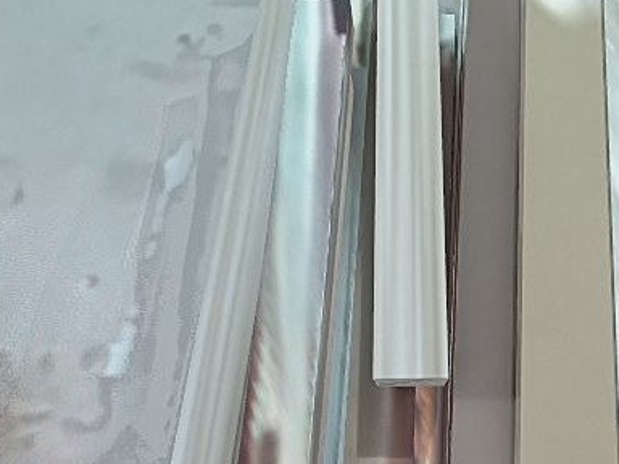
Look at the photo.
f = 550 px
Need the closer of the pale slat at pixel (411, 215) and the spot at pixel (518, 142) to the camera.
The pale slat at pixel (411, 215).
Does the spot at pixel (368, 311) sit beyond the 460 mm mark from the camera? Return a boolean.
False
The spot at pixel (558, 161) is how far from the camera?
Roughly 186 mm.
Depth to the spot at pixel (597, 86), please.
Roughly 194 mm.
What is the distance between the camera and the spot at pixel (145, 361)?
Roughly 248 mm.
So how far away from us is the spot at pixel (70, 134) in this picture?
Roughly 298 mm.
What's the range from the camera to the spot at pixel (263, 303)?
Roughly 175 mm.
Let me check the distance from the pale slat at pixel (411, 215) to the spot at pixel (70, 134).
Roughly 193 mm.
